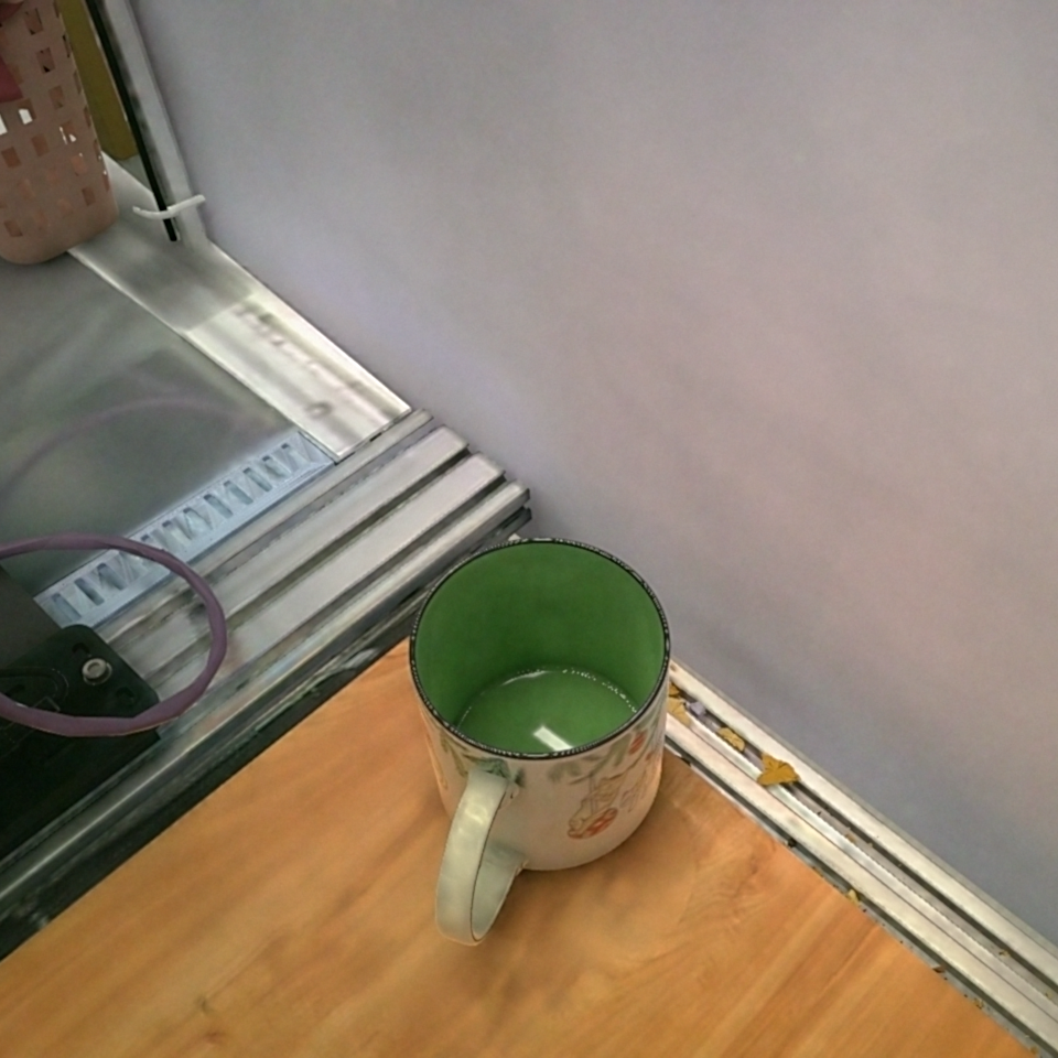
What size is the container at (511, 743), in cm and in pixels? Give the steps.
Physical span ≈ 14.3 cm
Edges: (528, 537), (562, 868)
Apparent span = sqrt((562 - 528)^2 + (868 - 537)^2) = 333 px
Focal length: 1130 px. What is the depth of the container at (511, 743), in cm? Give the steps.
Distance = focal length * physical span / apparent span = 1130 * 14.3 / 333 = 48.5 cm
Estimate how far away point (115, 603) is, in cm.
56.5
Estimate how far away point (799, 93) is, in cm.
35.0
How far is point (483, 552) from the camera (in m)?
0.464
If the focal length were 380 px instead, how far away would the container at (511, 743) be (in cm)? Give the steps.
Distance = focal length * physical span / apparent span = 380 * 14.3 / 333 = 16.3 cm
